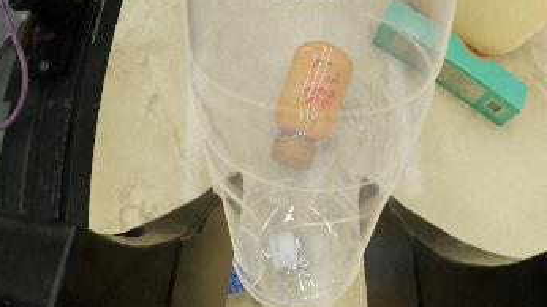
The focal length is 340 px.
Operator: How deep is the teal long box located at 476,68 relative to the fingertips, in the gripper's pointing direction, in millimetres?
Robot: 205
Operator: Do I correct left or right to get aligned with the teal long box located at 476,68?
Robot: right
